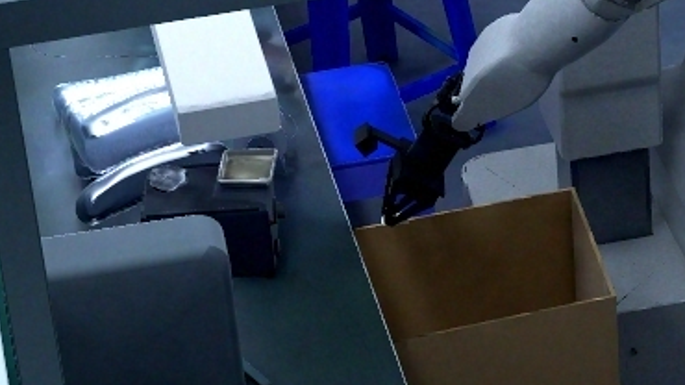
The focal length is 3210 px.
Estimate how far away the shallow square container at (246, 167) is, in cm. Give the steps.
Physical size ≈ 6.7 cm
Endpoints: (220, 167), (273, 167)
Size in the image = 273 - 220 = 53 px
Depth = focal length * physical size / size in the image = 3210 * 6.7 / 53 = 405.8 cm
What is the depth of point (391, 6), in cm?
580.4
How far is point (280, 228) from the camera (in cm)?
409.2
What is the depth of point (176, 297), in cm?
360.7
